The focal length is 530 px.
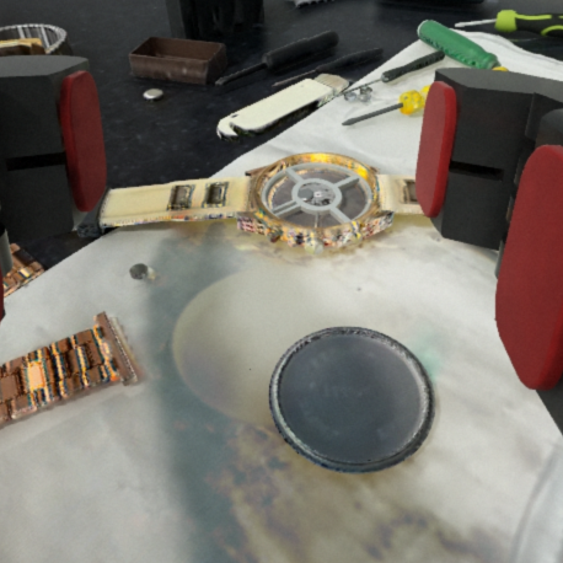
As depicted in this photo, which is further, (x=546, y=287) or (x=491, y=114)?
(x=491, y=114)

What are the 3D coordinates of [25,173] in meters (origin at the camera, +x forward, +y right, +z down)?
(0.124, -0.059, -0.025)

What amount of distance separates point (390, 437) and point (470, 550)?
3.2cm

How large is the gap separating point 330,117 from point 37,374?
0.183 meters

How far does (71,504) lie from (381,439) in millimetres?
84

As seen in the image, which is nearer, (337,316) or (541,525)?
(541,525)

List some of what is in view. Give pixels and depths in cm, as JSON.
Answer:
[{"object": "thin black screwdriver", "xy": [365, 57], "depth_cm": 31.4}, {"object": "rose gold bracelet links", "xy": [26, 386], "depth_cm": 16.2}, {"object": "spoked spacer ring", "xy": [342, 218], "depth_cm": 20.0}, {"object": "gold wristwatch", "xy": [169, 200], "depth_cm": 21.0}, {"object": "small brown box", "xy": [144, 63], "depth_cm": 30.7}]

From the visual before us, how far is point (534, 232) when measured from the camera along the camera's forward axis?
8.0 cm

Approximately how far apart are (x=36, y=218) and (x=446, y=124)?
0.102 metres

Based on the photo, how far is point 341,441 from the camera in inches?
5.87

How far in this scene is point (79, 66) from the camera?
0.140 meters

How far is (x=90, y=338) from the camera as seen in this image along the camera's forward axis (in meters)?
0.174

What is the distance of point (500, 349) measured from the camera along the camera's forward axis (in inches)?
6.68

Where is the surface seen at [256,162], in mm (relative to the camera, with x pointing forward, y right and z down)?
(245, -12, -55)

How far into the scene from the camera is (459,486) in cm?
14.1

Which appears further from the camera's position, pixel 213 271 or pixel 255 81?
pixel 255 81

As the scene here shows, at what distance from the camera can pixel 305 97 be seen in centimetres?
28.2

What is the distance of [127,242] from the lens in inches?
8.30
